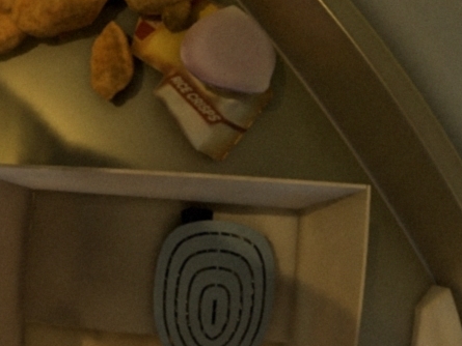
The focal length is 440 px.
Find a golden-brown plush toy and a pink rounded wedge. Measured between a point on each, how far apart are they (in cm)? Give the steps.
Golden-brown plush toy: pixel (27, 4), depth ≈ 31.6 cm
Pink rounded wedge: pixel (214, 41), depth ≈ 31.4 cm
Gap in the image plane ≈ 15.7 cm
Depth gap = 31.6 − 31.4 = 0.2 cm
Total distance = √(gap in the image plane² + depth gap²) = √(15.7² + 0.2²) = 15.7 cm
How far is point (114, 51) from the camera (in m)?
0.33
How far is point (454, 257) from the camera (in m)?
0.30
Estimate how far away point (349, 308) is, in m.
0.22
